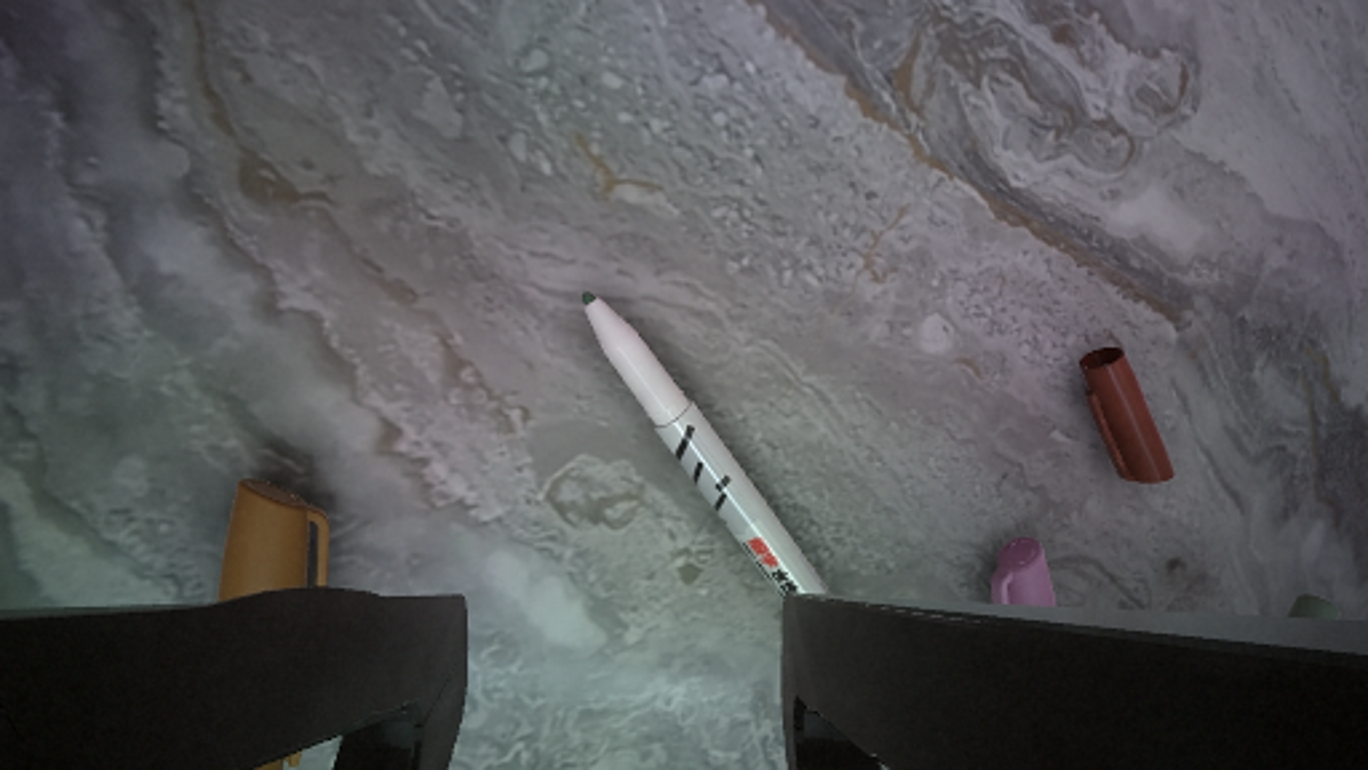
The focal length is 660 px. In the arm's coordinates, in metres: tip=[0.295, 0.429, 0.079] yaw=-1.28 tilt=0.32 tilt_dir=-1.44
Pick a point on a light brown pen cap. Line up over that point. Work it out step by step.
Light brown pen cap: at (281, 536)
Going straight down, the gripper lands at: (546, 484)
Gap right in the image ~ -0.047 m
Gap up in the image ~ -0.001 m
Image right, in the arm's axes = (cos(yaw), sin(yaw)) = (cos(-1.28), sin(-1.28)) = (0.287, -0.958)
Image up, in the arm's axes = (-sin(yaw), cos(yaw)) = (0.958, 0.287)
Move = gap right * image right + gap up * image up = -0.047 * (0.287, -0.958) + (-0.001) * (0.958, 0.287) = (-0.014, 0.045) m
Goal = tip + move = (0.295, 0.429) + (-0.014, 0.045) = (0.281, 0.474) m
Distance to move = sqrt((-0.014)**2 + 0.045**2) = 0.047 m
Lined up to begin with (within 0.02 m)? 0.047 >= 0.02, so no
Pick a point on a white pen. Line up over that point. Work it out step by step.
White pen: at (725, 498)
Going straight down, the gripper lands at: (546, 484)
Gap right in the image ~ 0.036 m
Gap up in the image ~ -0.004 m
Image right, in the arm's axes = (cos(yaw), sin(yaw)) = (cos(-1.28), sin(-1.28)) = (0.287, -0.958)
Image up, in the arm's axes = (-sin(yaw), cos(yaw)) = (0.958, 0.287)
Move = gap right * image right + gap up * image up = 0.036 * (0.287, -0.958) + (-0.004) * (0.958, 0.287) = (0.006, -0.036) m
Goal = tip + move = (0.295, 0.429) + (0.006, -0.036) = (0.301, 0.393) m
Distance to move = sqrt(0.006**2 + (-0.036)**2) = 0.036 m
Lined up to begin with (within 0.02 m)? 0.036 >= 0.02, so no
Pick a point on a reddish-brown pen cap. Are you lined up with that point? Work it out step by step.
Reddish-brown pen cap: at (1115, 386)
Going straight down, the gripper lands at: (546, 484)
Gap right in the image ~ 0.147 m
Gap up in the image ~ 0.017 m
Image right, in the arm's axes = (cos(yaw), sin(yaw)) = (cos(-1.28), sin(-1.28)) = (0.287, -0.958)
Image up, in the arm's axes = (-sin(yaw), cos(yaw)) = (0.958, 0.287)
Move = gap right * image right + gap up * image up = 0.147 * (0.287, -0.958) + 0.017 * (0.958, 0.287) = (0.058, -0.136) m
Goal = tip + move = (0.295, 0.429) + (0.058, -0.136) = (0.353, 0.293) m
Distance to move = sqrt(0.058**2 + (-0.136)**2) = 0.148 m
Lined up (within 0.02 m)? 0.148 >= 0.02, so no
